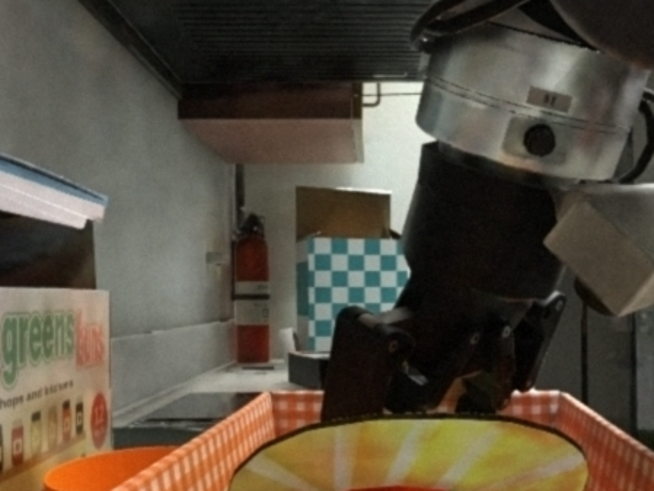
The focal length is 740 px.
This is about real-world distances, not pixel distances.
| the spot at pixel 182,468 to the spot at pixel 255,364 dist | 5 feet. |
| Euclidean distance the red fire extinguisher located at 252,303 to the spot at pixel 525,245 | 5 feet. |
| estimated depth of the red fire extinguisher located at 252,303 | 6 feet. |
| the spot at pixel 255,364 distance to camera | 6 feet. |
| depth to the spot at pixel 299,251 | 6 feet. |
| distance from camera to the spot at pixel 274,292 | 6 feet. |
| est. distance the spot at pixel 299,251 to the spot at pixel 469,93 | 5 feet. |
